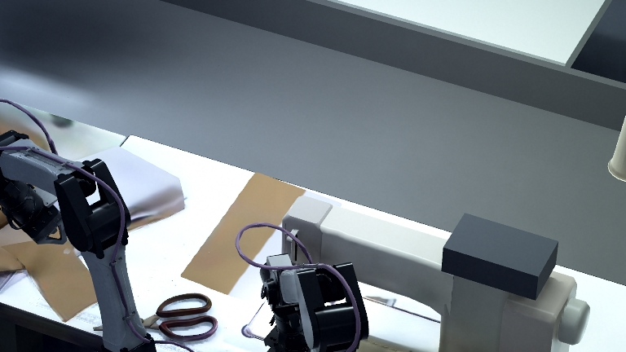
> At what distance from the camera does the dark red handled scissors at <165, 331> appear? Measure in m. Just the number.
4.22
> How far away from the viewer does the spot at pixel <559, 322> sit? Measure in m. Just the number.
4.00
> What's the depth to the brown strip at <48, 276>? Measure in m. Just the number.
4.34
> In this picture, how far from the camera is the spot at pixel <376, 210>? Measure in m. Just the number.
4.51
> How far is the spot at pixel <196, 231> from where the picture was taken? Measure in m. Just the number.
4.45
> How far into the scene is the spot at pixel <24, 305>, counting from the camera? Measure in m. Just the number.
4.28
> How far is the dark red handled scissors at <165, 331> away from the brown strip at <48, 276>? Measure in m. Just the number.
0.27
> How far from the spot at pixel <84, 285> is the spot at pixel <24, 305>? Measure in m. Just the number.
0.12
